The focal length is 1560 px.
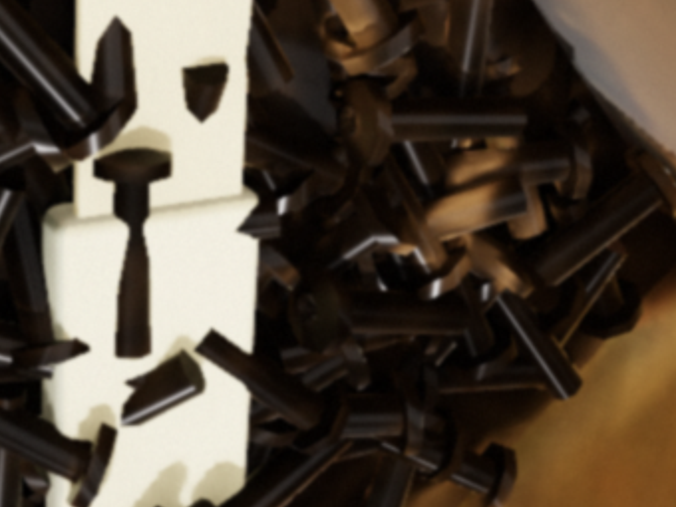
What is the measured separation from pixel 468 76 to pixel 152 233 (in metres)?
0.047

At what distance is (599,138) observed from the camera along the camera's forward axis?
8.47 inches

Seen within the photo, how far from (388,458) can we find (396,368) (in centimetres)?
1.3

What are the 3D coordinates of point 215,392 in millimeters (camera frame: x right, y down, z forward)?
(-14, 16, 186)

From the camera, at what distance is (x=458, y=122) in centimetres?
19.0

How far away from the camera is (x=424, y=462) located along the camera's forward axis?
211 mm

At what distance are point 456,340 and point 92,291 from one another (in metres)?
0.057

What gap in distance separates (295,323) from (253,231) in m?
0.016

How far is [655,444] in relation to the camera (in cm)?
21.6

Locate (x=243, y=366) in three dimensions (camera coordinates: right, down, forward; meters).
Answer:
(-0.011, 0.013, 0.186)

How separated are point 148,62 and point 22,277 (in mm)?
28

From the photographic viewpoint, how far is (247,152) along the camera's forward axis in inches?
7.04

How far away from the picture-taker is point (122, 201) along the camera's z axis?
0.170m

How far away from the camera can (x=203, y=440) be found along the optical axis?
0.188 meters

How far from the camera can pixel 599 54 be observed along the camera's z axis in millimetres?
198

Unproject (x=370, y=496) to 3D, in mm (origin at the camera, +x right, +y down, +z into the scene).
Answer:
(4, 33, 212)

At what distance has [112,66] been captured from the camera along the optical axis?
162 mm

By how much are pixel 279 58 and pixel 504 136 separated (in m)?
0.036
